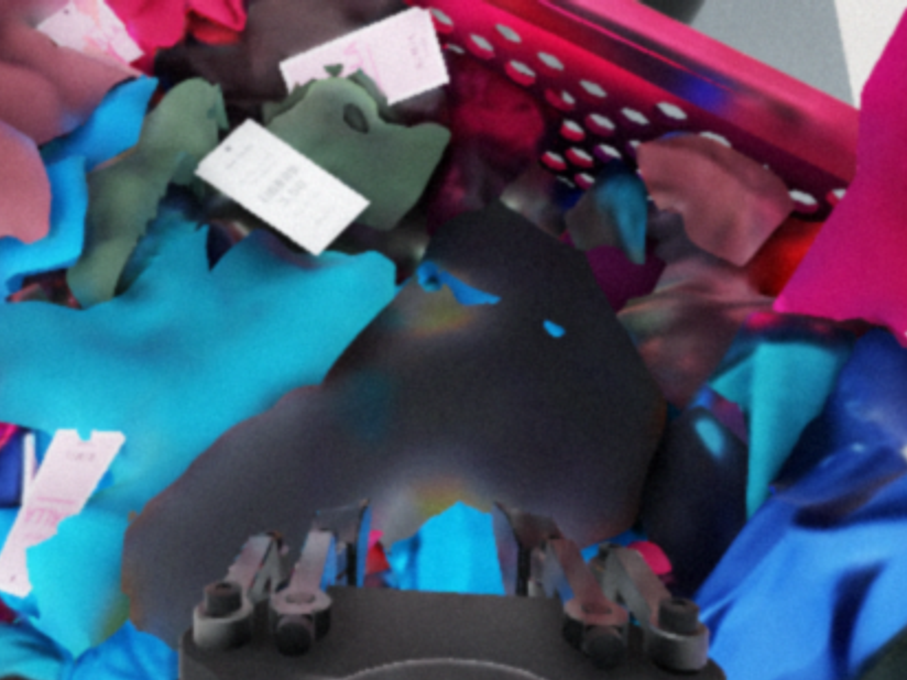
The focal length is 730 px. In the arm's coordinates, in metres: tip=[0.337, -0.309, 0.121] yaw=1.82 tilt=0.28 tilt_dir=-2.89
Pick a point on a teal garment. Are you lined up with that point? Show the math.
Teal garment: pixel (188, 368)
Going straight down, the gripper lands at: (426, 504)
Gap right in the picture ≈ -0.111 m
Gap up in the picture ≈ 0.057 m
Picture right, in the arm's axes = (cos(yaw), sin(yaw)) = (cos(1.82), sin(1.82)) = (-0.247, 0.969)
Picture up, in the arm's axes = (-sin(yaw), cos(yaw)) = (-0.969, -0.247)
Move = gap right · picture right + gap up · picture up = -0.111 · (-0.247, 0.969) + 0.057 · (-0.969, -0.247) = (-0.028, -0.122) m
New position = tip + move = (0.337, -0.309) + (-0.028, -0.122) = (0.309, -0.431) m
Length of the move = √((-0.028)² + (-0.122)²) = 0.125 m
Lined up (within 0.02 m)? 0.125 ≥ 0.02, so no
